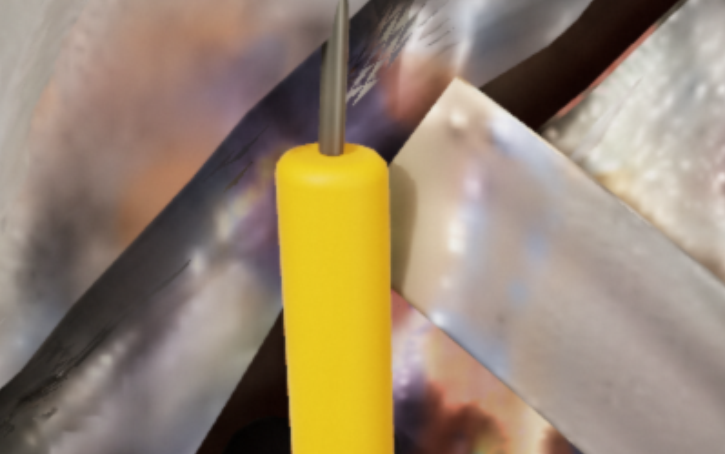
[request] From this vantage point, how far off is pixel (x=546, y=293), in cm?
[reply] 10.4 cm
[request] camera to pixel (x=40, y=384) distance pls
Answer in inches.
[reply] 4.3 in
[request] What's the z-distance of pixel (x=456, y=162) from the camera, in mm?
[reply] 104 mm
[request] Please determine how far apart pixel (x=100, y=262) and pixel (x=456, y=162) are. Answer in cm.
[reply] 3.8 cm
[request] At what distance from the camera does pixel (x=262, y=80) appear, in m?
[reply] 0.092 m
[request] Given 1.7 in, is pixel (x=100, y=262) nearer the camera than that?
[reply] nope
